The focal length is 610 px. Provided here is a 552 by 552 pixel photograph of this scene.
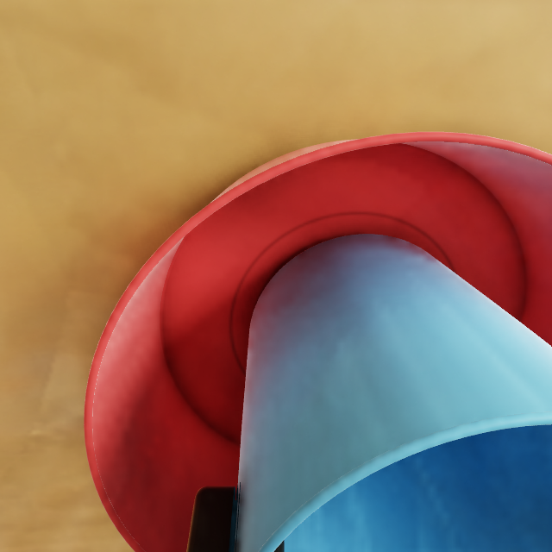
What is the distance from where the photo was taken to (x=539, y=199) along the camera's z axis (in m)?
0.134

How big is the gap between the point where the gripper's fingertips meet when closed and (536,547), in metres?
0.064

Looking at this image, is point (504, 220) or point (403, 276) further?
point (504, 220)

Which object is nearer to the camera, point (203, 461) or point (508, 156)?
point (508, 156)

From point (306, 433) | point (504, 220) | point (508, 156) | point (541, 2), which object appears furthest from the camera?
point (504, 220)

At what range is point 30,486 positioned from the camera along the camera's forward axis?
0.586 feet

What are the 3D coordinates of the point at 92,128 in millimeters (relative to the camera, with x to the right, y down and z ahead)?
(-41, -33, 137)

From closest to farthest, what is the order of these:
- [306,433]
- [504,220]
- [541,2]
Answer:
1. [306,433]
2. [541,2]
3. [504,220]

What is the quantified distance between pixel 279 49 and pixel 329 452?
0.091 metres

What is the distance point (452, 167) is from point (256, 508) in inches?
3.81

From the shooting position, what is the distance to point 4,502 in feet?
0.591

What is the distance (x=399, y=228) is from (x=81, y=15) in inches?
3.42

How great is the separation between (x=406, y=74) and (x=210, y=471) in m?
0.112

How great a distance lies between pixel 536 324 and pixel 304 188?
74 mm

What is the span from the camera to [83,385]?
166 mm

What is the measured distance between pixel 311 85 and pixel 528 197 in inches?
2.14

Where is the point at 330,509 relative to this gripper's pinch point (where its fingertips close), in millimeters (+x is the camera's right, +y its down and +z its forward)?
(19, 13, 40)

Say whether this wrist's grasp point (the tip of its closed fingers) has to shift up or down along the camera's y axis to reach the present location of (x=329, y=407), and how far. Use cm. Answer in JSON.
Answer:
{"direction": "up", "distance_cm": 2.4}

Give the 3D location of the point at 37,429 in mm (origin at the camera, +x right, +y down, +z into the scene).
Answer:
(-66, 43, 170)

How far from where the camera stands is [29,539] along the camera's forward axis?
187 mm

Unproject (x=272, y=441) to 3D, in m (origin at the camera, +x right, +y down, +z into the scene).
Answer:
(-0.001, 0.025, 0.094)

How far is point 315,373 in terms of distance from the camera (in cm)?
9.8

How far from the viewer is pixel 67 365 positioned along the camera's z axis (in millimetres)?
162

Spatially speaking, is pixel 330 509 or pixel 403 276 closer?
pixel 403 276

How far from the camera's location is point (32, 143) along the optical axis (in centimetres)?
13.7

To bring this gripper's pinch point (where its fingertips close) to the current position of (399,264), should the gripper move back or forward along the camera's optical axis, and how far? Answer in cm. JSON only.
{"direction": "forward", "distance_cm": 2.1}

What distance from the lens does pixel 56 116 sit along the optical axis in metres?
0.135
